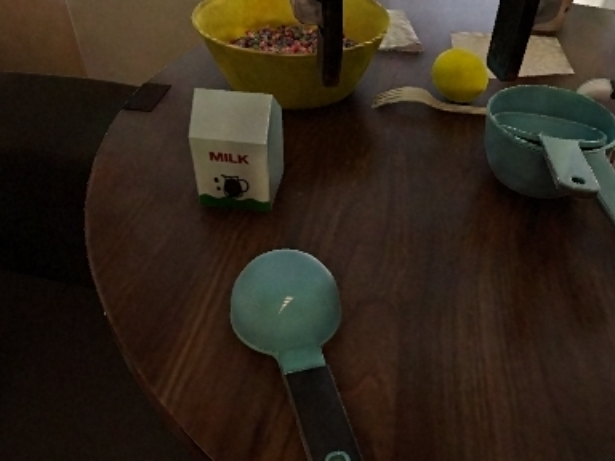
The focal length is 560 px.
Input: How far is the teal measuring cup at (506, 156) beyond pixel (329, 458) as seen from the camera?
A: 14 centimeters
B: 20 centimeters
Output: A
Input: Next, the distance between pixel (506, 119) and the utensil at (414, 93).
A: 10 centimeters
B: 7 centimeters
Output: A
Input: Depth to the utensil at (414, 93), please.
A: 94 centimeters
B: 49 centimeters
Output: B
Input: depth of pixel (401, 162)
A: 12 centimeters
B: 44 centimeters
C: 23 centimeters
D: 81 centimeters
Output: B
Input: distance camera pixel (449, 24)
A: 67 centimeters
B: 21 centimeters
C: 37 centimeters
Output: A
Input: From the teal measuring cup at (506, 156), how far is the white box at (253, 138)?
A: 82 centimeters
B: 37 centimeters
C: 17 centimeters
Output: C
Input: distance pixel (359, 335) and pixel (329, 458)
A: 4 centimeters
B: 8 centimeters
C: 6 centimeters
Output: B
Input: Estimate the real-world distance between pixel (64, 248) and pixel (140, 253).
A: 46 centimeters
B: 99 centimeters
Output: B
